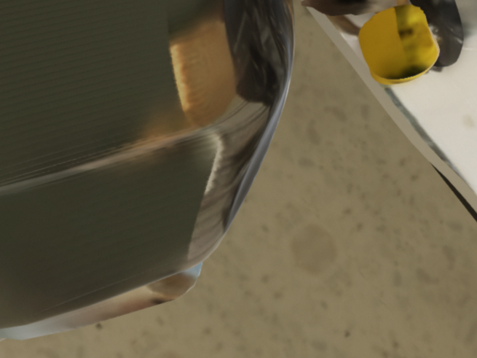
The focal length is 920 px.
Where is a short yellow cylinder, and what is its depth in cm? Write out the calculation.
Location: (407, 34)
Endpoints: (364, 59), (431, 31)
Size in the image = √((431 - 364)² + (59 - 31)²) = 73 px
True size ≈ 6.1 cm
Depth = focal length · true size / size in the image = 920 · 6.1 / 73 = 76.9 cm
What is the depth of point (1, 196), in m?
0.882
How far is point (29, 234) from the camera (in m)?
0.877
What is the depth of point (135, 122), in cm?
74.7
